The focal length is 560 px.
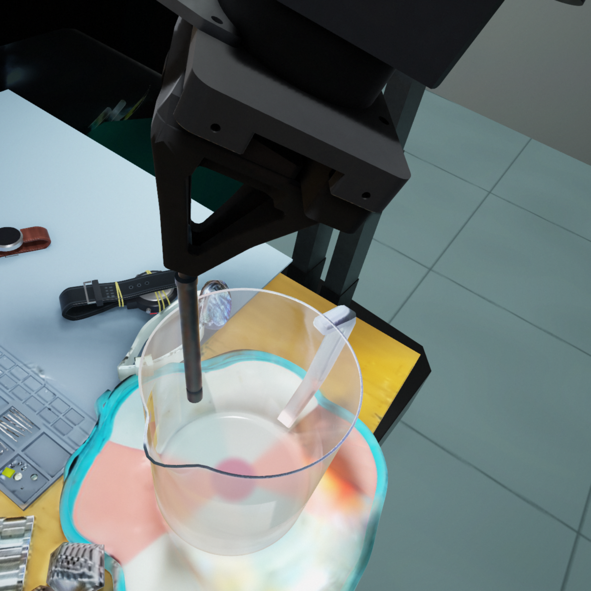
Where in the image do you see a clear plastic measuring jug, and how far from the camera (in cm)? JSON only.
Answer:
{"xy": [265, 358], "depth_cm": 39.0}

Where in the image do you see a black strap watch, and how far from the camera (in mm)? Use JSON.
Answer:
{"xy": [145, 286], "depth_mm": 493}

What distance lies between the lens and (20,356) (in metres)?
0.45

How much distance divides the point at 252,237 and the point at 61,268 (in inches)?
14.55

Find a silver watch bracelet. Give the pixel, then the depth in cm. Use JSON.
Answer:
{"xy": [67, 571], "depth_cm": 33.7}

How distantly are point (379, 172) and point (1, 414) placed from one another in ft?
1.24

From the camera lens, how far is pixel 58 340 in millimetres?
465

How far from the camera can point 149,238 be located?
56.3 centimetres

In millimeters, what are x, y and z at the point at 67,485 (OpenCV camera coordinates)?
(-156, 130, 380)

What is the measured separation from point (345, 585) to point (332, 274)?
2.874ft

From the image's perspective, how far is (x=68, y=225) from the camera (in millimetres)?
556

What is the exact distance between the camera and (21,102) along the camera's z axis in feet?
2.24

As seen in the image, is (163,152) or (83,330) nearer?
(163,152)

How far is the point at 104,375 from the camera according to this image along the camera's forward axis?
1.477 feet

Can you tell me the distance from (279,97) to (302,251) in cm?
108.6

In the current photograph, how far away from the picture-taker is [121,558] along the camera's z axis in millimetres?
358

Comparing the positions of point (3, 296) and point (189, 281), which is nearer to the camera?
point (189, 281)

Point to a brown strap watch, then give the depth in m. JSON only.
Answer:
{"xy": [9, 241], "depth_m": 0.507}

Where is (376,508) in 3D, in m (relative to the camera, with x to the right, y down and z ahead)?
(0.059, 0.155, 0.405)

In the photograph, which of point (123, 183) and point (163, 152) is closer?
point (163, 152)

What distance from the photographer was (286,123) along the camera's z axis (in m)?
0.14
